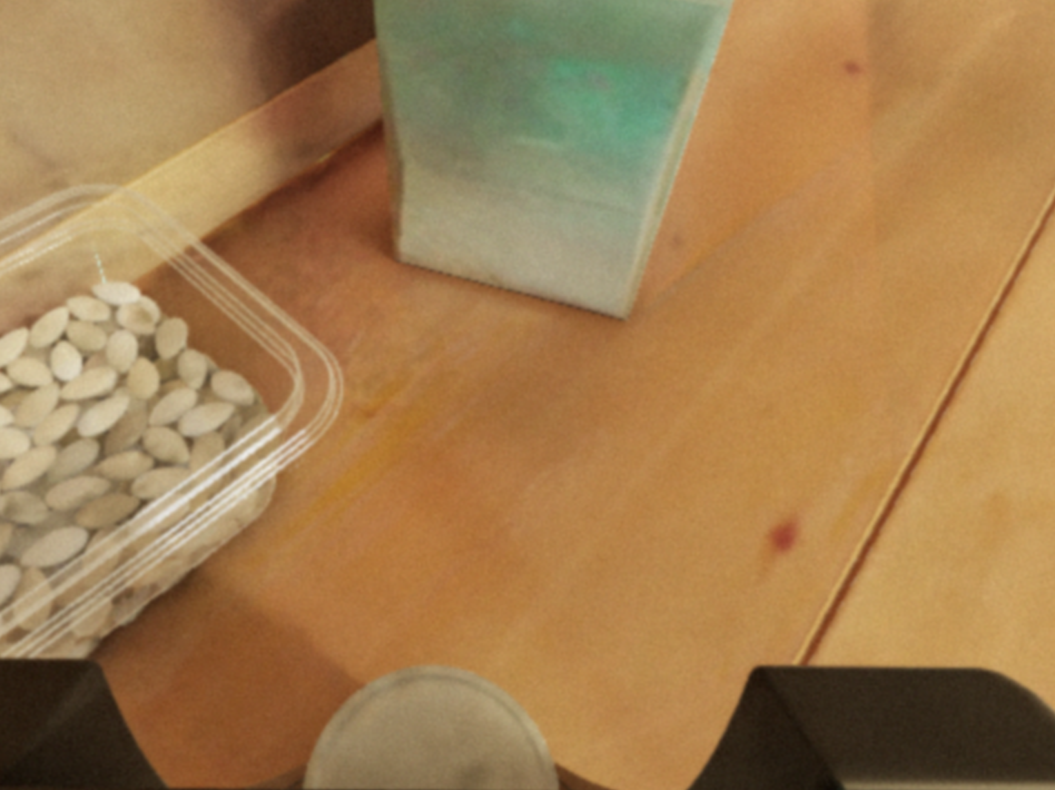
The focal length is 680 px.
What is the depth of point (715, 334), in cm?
29.9
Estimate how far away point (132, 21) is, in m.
0.25
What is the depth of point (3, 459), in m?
0.21
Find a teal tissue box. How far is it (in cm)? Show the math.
Location: (559, 141)
Endpoints: (374, 9), (703, 95)
Size in the image = √((703 − 374)² + (95 − 9)²) = 340 px
Actual size ≈ 11.2 cm
Depth = focal length × actual size ÷ size in the image = 680 × 11.2 ÷ 340 = 22.4 cm
